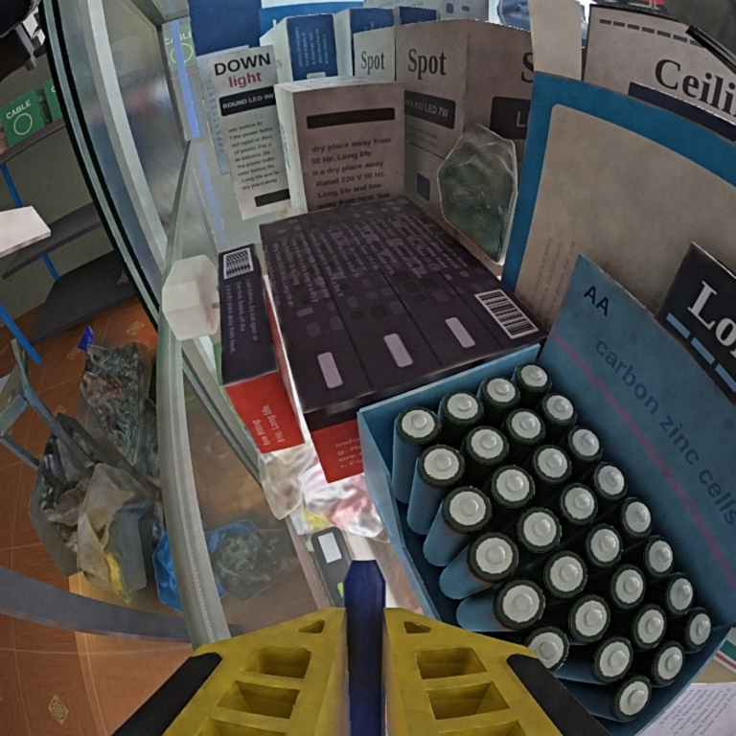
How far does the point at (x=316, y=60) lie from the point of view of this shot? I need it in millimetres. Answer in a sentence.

In camera coordinates, the point at (x=316, y=60) has a depth of 221 mm.

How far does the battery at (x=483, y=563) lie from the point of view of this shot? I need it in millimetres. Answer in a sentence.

In camera coordinates, the battery at (x=483, y=563) has a depth of 74 mm.

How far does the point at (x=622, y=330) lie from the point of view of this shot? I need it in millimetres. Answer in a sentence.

In camera coordinates, the point at (x=622, y=330) has a depth of 78 mm.

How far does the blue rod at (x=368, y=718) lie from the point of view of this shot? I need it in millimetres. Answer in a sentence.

In camera coordinates, the blue rod at (x=368, y=718) has a depth of 59 mm.

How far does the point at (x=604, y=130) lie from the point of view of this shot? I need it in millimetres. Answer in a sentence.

In camera coordinates, the point at (x=604, y=130) has a depth of 70 mm.

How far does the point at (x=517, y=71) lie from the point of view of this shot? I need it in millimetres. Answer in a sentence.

In camera coordinates, the point at (x=517, y=71) has a depth of 127 mm.

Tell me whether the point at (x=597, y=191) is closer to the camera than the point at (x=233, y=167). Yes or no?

yes

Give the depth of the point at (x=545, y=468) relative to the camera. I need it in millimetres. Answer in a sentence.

The range from the camera to the point at (x=545, y=468) is 89 mm.

